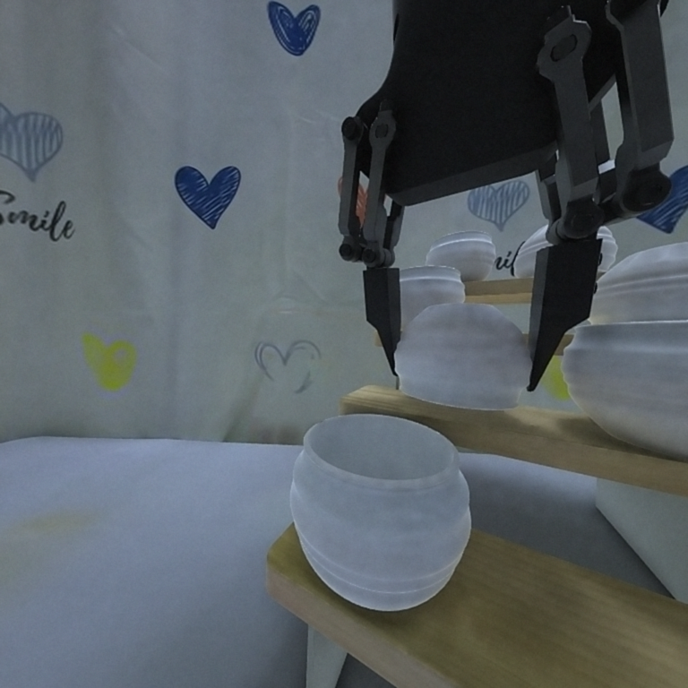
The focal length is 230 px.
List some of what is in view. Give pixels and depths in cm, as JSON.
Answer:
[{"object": "white pot", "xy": [409, 523], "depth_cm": 5.5}]

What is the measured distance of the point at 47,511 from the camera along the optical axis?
0.17 metres

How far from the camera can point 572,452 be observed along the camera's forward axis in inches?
3.32

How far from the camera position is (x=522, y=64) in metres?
0.07

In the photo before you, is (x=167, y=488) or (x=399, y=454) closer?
(x=399, y=454)

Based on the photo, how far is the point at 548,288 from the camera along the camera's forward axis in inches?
3.22

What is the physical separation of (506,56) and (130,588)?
0.912 feet

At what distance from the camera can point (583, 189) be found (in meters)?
0.07

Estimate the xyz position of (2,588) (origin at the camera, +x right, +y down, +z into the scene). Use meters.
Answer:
(-0.178, 0.127, 0.118)

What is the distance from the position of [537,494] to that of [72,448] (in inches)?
19.46

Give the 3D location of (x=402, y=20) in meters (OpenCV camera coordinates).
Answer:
(0.020, -0.109, 0.076)

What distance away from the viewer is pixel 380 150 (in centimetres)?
8.9

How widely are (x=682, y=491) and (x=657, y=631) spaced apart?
4.1cm

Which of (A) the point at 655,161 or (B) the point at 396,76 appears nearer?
(A) the point at 655,161

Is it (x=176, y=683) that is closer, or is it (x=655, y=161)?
(x=655, y=161)

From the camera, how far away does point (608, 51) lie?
61 millimetres

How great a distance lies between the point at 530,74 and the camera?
6.9cm

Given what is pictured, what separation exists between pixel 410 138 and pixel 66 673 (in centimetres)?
25.0
